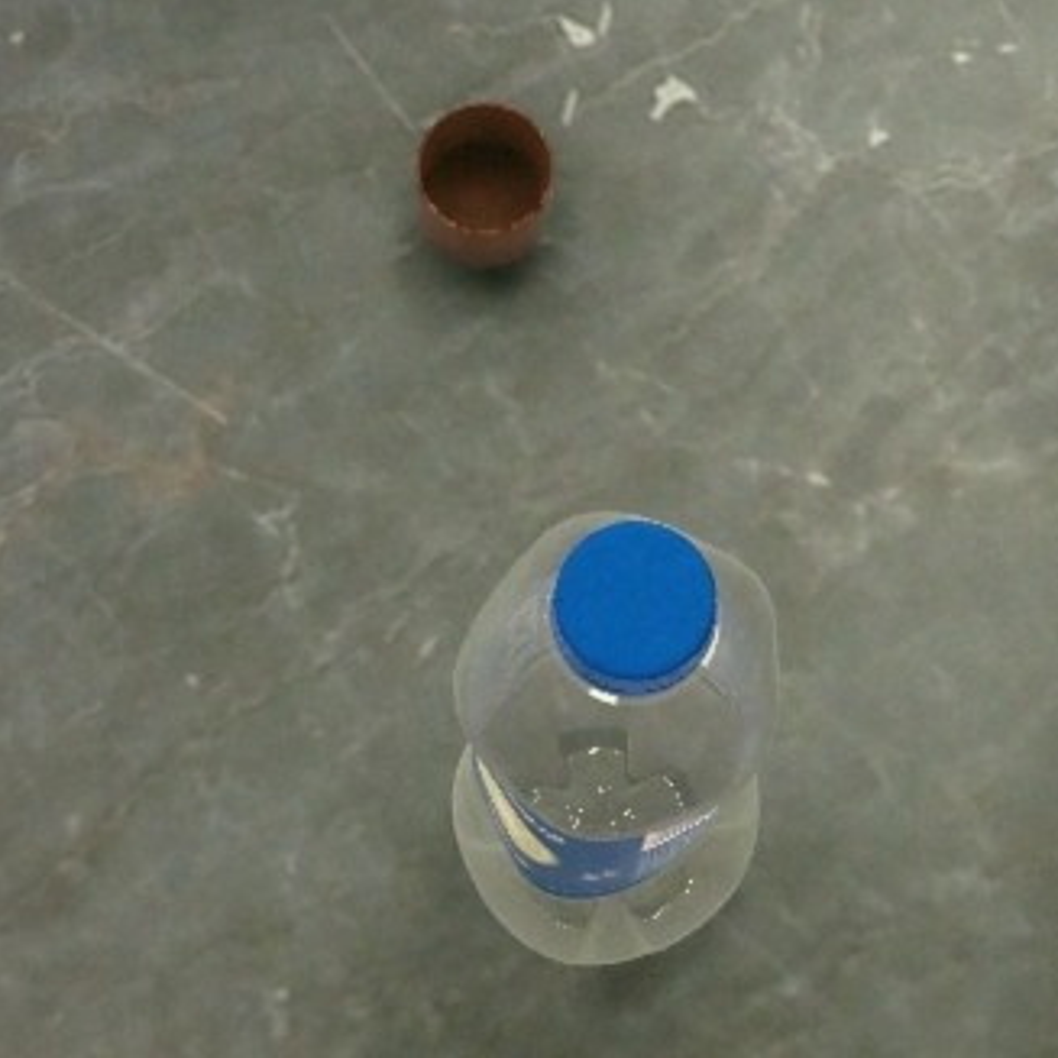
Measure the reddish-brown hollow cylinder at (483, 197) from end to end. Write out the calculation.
True size ≈ 3.8 cm
Edges: (483, 100), (483, 267)
Size in the image = 267 − 100 = 167 px
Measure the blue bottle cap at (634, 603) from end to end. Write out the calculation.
True size ≈ 3.1 cm
Edges: (634, 520), (634, 694)
Size in the image = 694 − 520 = 174 px
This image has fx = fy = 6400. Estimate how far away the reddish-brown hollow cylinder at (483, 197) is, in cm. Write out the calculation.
Depth = focal length × true size / size in the image = 6400 × 3.8 / 167 = 145.6 cm
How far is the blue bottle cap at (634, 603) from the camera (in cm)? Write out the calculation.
Depth = focal length × true size / size in the image = 6400 × 3.1 / 174 = 114.0 cm
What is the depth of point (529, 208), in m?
1.403
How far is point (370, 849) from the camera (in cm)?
136.8
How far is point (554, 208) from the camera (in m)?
1.405
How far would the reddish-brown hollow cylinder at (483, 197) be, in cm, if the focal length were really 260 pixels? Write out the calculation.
Depth = focal length × true size / size in the image = 260 × 3.8 / 167 = 5.9 cm
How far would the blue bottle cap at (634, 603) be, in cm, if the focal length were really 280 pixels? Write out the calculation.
Depth = focal length × true size / size in the image = 280 × 3.1 / 174 = 5.0 cm
